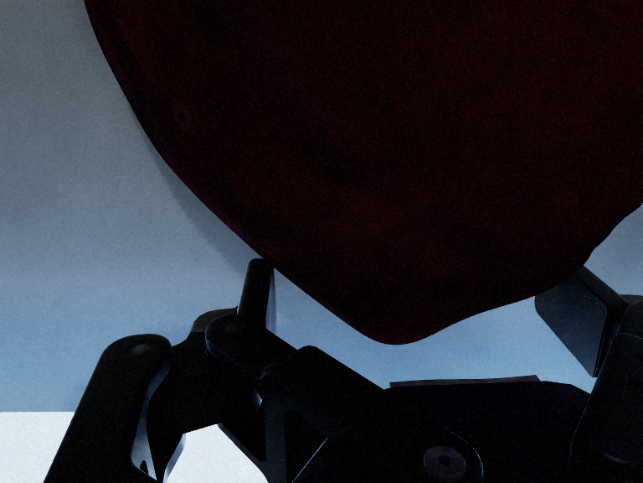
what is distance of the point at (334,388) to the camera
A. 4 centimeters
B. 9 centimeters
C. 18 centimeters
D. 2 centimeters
B
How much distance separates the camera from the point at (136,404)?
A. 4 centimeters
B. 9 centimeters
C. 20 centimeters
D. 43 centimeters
B
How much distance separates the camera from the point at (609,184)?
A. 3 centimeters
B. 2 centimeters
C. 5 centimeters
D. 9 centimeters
D
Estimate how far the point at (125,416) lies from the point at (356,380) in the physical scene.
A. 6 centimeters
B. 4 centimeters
B
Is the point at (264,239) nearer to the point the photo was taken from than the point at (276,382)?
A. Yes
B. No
B
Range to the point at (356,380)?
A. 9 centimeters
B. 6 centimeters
A
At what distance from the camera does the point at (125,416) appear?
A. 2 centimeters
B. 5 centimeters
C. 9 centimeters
C
